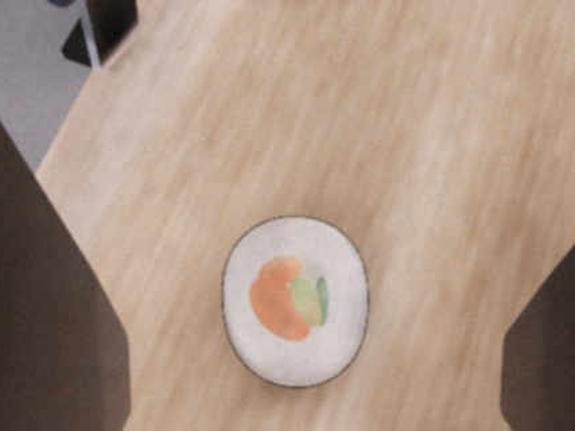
**Please report the distance between the lens and the sushi roll at (306, 321). (Unit: centimetres) Round it.**
About 14 centimeters

**Can you tell how far the point at (340, 362) is from the camera? (Unit: centimetres) Round it.**
About 14 centimeters

**How far are the point at (43, 275) and the sushi roll at (306, 321) from each other? (Unit: centimetres) Round it.**
About 8 centimeters

**Find the distance between the point at (306, 232) and the camera. (Unit: centimetres) Round it.**
About 14 centimeters

**At what distance from the camera does the point at (47, 279) appear? (Unit: centimetres) Round it.**
About 6 centimeters

**Depth estimate for the point at (61, 314), please. (Unit: centimetres) Round it.**
About 7 centimeters

**Between the point at (263, 295) and the point at (521, 426), which is nearer the lens?**
The point at (521, 426)

**Does the point at (43, 275) sit beyond the 3 centimeters mark from the camera? Yes or no?**
Yes

